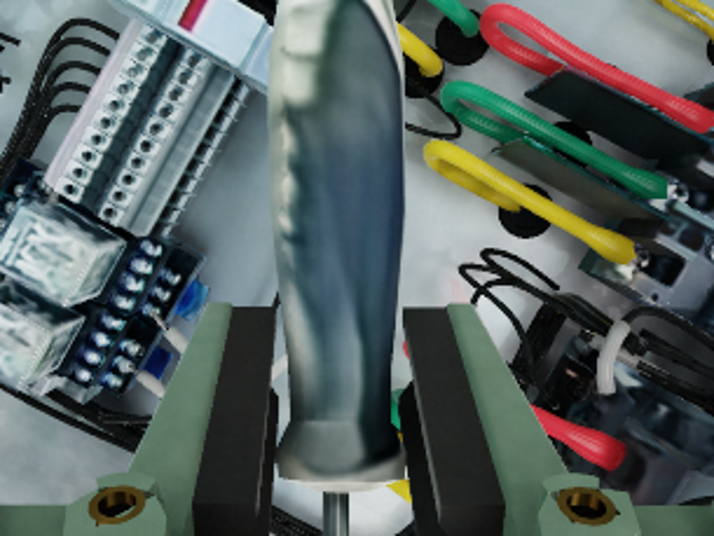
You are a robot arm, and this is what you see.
Query: Guess how far point (x=193, y=534) is from the lens. Roughly is fine.
Result: about 10 centimeters
Query: Distance from point (x=324, y=469) to the plug-in relay at pixel (x=43, y=253)? Roughly is fine.
Result: about 15 centimeters
Query: Which sits closer to the camera, point (x=373, y=401) or the plug-in relay at pixel (x=43, y=253), in this frame?
Result: point (x=373, y=401)
Query: Depth-wise, point (x=314, y=87) or point (x=427, y=29): which comes first?
Result: point (x=314, y=87)
Query: From the camera's viewpoint, is point (x=230, y=289) closer in than point (x=626, y=443)?
Result: no
Query: please estimate depth for point (x=324, y=469)
Roughly is fine.
Result: about 13 centimeters
